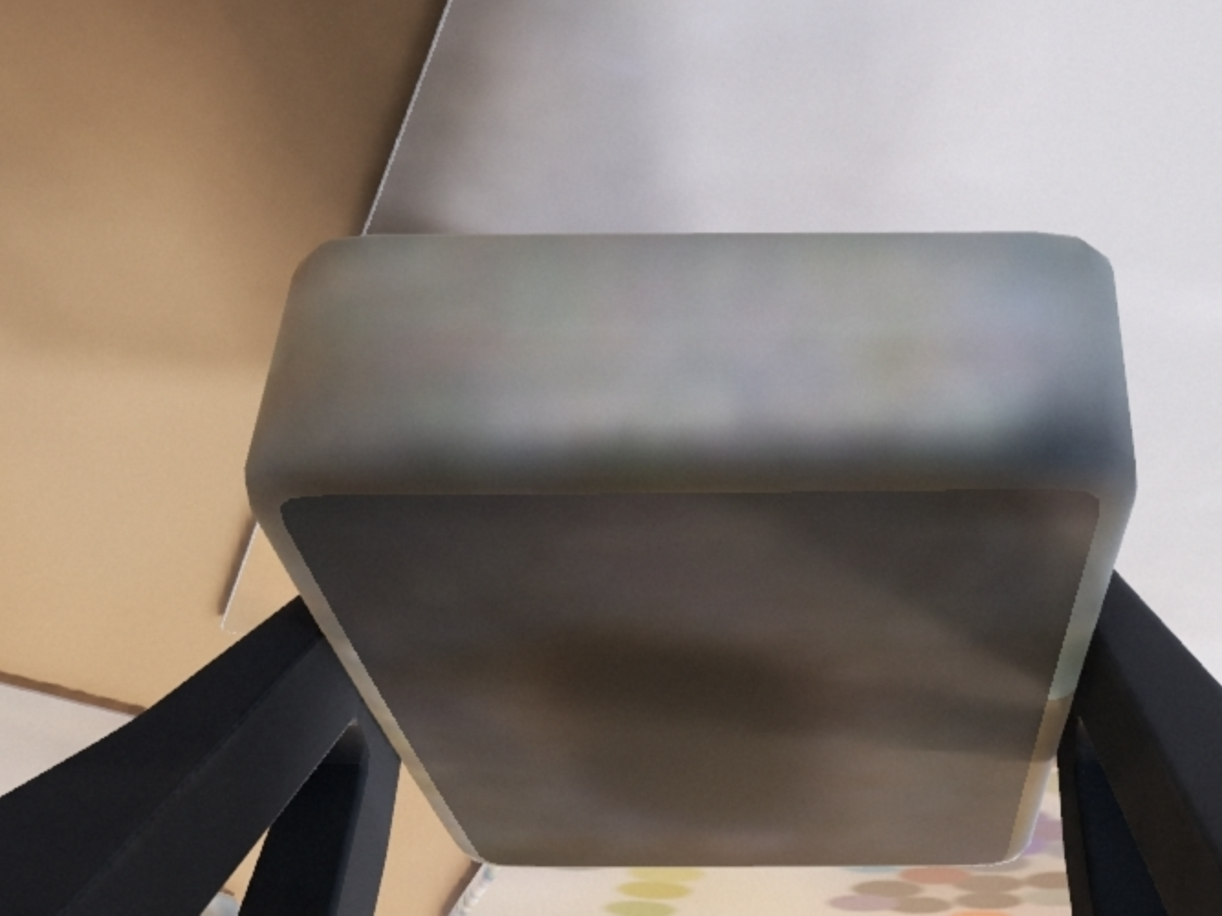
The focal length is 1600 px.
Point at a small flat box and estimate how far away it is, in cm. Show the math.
Pixel: (869, 482)
Edge pixels: (275, 552), (1119, 548)
Apparent span = sqrt((1119 - 275)^2 + (552 - 548)^2) = 844 px
Physical span ≈ 5.6 cm
Depth = focal length * physical span / apparent span = 1600 * 5.6 / 844 = 10.6 cm
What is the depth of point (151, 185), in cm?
15.5
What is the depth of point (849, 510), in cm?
10.1
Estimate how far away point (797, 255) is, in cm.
10.6
